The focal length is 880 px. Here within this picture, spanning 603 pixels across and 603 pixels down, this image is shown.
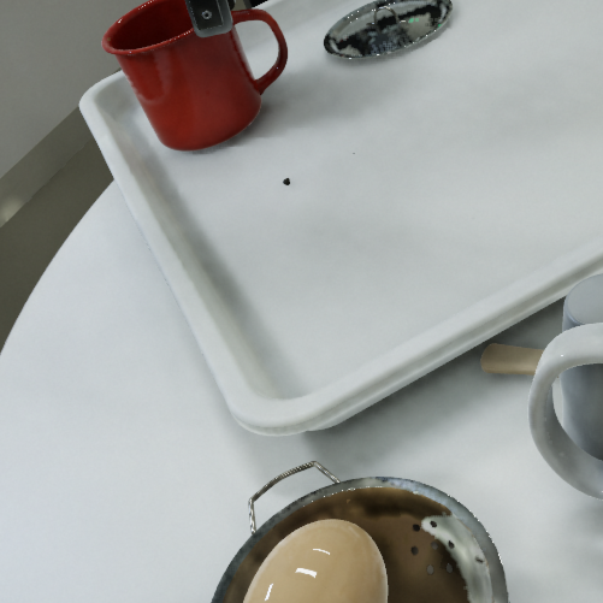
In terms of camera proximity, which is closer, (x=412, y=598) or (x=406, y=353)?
(x=412, y=598)

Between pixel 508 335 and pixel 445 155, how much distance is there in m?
0.154

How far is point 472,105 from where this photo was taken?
1.779 ft

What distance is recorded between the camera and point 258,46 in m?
0.714

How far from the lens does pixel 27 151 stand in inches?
93.11

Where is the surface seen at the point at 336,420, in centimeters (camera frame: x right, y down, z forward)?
(1.5, 5.2, 37.9)

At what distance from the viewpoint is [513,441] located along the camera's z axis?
0.347m

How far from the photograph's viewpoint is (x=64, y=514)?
40.0cm

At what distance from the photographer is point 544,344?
380mm

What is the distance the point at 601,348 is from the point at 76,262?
1.276 feet

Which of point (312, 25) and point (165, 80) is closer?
point (165, 80)

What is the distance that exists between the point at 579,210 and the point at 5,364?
32.6 centimetres

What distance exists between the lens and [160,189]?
1.934 ft

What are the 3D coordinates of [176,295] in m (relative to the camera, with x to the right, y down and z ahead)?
(-0.063, -0.003, 0.445)

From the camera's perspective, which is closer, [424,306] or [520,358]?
[520,358]

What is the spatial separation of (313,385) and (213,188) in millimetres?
211

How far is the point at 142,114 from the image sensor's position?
693 mm
